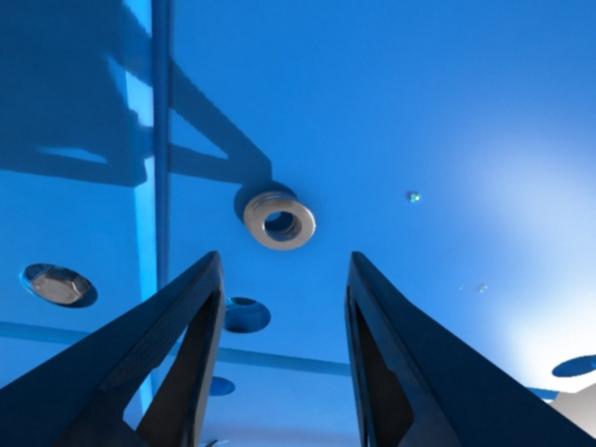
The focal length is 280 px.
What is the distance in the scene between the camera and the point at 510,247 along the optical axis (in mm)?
151

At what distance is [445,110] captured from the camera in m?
0.11

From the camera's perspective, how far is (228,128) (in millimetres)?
109

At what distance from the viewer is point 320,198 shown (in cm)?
13.0

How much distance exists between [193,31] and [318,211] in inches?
3.32

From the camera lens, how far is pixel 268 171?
0.12 meters

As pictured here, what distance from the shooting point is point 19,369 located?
22.2 cm

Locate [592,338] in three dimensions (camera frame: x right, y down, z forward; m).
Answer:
(0.223, 0.087, 0.210)

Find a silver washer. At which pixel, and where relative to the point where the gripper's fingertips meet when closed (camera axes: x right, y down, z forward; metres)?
(297, 206), offset (0.005, -0.023, 0.017)

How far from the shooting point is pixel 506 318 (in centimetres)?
19.2

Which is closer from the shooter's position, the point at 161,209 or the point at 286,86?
the point at 286,86

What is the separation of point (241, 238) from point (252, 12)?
0.09m

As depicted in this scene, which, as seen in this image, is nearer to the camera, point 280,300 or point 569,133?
point 569,133

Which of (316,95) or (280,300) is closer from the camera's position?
(316,95)

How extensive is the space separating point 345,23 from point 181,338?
20.9 centimetres

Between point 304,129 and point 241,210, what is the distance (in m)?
0.05

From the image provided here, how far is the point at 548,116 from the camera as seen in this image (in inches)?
4.26

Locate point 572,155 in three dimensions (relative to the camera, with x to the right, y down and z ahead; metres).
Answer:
(0.117, -0.029, 0.118)
